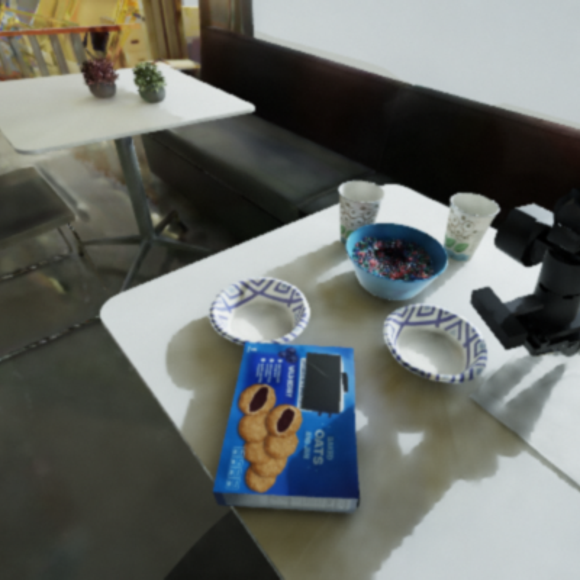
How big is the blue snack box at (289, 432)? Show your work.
Real span ≈ 19.5 cm
Opposite edges: (285, 508), (295, 345)
Apparent span = √((295 − 285)² + (508 − 345)²) = 163 px
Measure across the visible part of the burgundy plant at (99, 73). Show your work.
Real span ≈ 15.3 cm
Opposite edges: (96, 58), (104, 98)
Apparent span = √((104 − 96)² + (98 − 58)²) = 41 px
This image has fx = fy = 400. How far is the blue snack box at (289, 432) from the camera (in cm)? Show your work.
Depth = focal length × real span / apparent span = 400 × 19.5 / 163 = 47.9 cm
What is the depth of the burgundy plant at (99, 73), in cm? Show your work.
Depth = focal length × real span / apparent span = 400 × 15.3 / 41 = 149.3 cm
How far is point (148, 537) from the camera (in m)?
1.05
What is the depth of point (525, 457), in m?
0.48
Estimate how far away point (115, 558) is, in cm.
101.2
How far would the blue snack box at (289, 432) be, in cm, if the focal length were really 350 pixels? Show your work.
Depth = focal length × real span / apparent span = 350 × 19.5 / 163 = 41.9 cm
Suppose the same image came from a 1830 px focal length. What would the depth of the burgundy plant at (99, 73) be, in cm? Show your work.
Depth = focal length × real span / apparent span = 1830 × 15.3 / 41 = 682.9 cm
